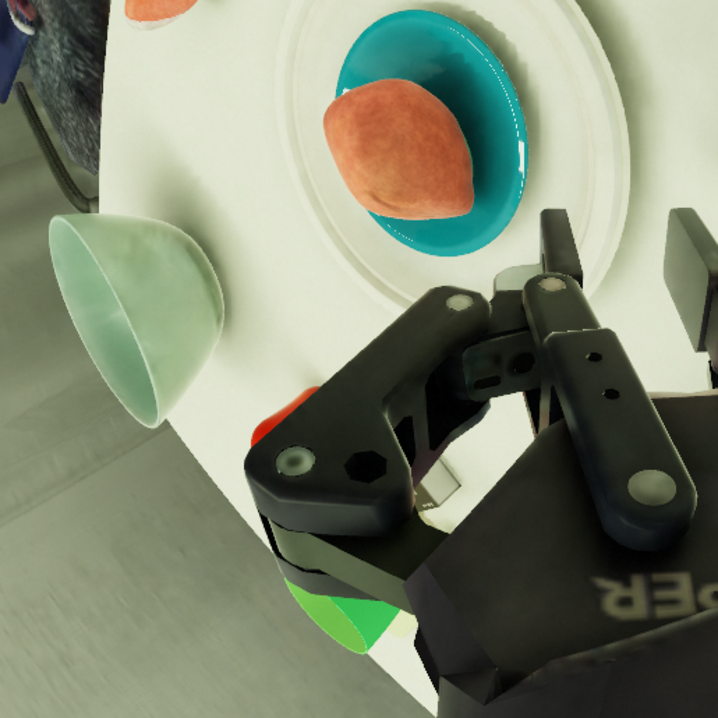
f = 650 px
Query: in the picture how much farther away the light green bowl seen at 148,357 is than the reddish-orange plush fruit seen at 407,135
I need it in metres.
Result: 0.193 metres
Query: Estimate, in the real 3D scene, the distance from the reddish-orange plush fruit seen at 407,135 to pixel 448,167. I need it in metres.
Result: 0.018 metres
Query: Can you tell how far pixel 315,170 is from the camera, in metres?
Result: 0.296 metres
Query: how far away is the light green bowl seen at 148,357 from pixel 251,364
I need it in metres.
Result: 0.112 metres
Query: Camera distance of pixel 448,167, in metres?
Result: 0.205 metres
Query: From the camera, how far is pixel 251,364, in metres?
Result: 0.492 metres
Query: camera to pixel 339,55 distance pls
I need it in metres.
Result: 0.261 metres
